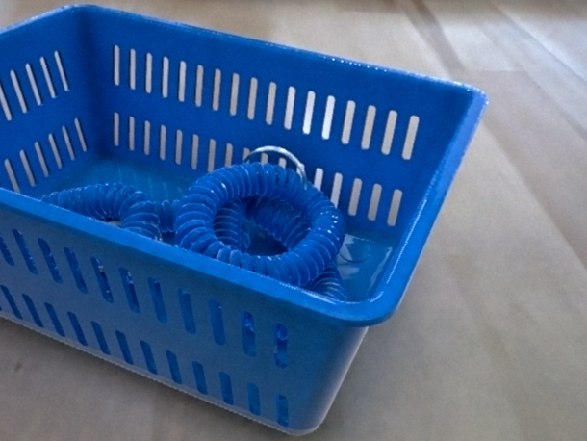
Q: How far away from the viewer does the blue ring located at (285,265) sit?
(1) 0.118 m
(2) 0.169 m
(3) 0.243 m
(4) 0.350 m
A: (2)
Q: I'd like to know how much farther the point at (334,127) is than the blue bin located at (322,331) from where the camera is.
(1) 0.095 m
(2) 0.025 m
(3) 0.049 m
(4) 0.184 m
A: (1)
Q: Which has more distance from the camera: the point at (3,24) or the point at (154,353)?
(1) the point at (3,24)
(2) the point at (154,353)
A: (1)
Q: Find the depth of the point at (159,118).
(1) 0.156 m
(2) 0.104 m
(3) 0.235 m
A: (3)
